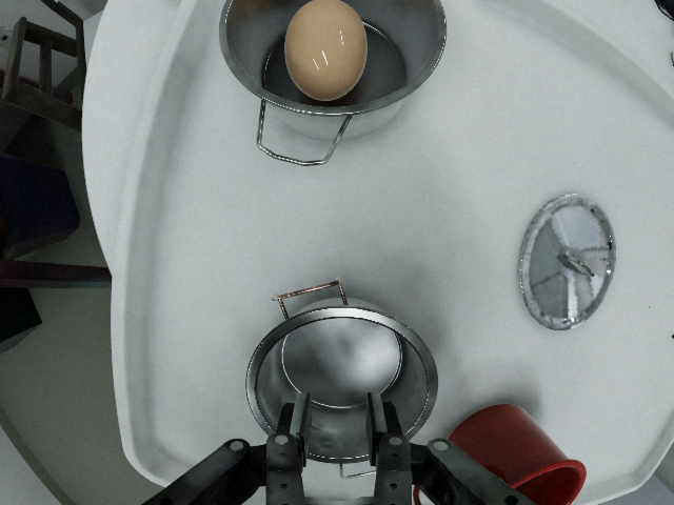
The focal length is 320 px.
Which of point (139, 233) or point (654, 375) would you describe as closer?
point (139, 233)

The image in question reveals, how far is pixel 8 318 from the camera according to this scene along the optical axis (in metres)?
0.79

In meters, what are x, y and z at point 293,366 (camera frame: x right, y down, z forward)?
(-0.028, 0.074, 0.195)

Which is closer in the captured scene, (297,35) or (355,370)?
(297,35)

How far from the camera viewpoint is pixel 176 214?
182mm

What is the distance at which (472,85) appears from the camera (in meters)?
0.17

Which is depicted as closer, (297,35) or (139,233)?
(297,35)

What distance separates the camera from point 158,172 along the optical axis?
0.548 feet

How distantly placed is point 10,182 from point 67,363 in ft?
2.83

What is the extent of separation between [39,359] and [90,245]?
2.587ft

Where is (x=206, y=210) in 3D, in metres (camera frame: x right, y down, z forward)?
(-0.080, -0.026, 0.182)

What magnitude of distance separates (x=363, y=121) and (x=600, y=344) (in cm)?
26.1

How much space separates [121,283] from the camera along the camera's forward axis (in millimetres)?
163

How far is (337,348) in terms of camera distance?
193 mm

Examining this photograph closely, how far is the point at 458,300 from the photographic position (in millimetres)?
190

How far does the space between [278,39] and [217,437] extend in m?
0.29

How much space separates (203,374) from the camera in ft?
0.65
